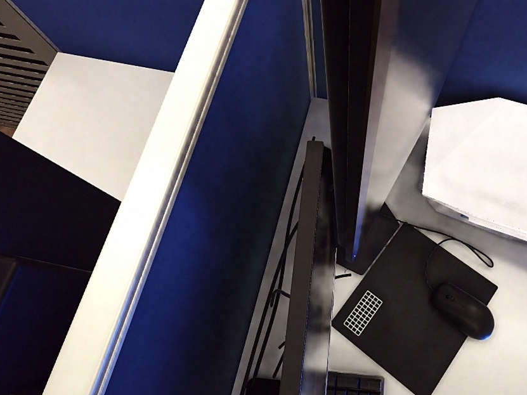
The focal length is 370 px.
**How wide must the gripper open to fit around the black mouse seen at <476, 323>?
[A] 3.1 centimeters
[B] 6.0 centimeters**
[B] 6.0 centimeters

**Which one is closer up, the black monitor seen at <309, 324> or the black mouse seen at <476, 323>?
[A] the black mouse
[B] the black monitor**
[B] the black monitor

